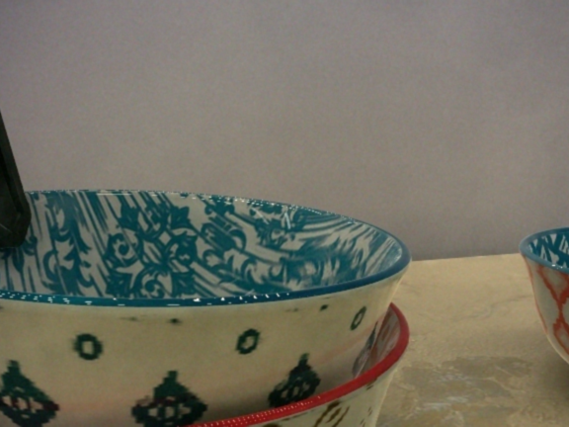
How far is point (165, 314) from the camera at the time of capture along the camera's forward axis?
92 millimetres

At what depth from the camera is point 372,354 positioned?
0.159 metres

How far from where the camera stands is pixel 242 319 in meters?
0.097

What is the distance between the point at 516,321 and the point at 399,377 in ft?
0.327

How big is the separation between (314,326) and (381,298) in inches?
0.79

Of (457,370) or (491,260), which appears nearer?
(457,370)

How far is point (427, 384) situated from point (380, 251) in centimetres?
11.6

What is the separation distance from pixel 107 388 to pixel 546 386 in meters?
0.204

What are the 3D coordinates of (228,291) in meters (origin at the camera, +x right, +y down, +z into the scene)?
(-0.017, 0.024, 0.197)

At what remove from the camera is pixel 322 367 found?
0.114 metres

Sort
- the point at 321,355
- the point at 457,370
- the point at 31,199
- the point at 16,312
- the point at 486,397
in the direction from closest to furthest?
1. the point at 16,312
2. the point at 321,355
3. the point at 31,199
4. the point at 486,397
5. the point at 457,370

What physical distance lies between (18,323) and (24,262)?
93 mm

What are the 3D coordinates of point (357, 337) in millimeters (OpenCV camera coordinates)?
(14, 24, 119)

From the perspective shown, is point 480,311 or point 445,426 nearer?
point 445,426

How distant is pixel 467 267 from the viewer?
438 millimetres

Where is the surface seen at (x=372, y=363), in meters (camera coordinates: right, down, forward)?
(0.022, 0.037, 0.156)

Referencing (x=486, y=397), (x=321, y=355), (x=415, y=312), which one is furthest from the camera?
(x=415, y=312)

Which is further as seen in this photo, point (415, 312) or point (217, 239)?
point (415, 312)

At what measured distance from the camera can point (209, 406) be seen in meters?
0.103

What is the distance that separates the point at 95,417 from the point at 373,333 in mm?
57

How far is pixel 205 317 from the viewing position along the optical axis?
3.70 inches

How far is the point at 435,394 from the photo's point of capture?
0.242 meters

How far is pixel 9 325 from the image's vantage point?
9.3 cm
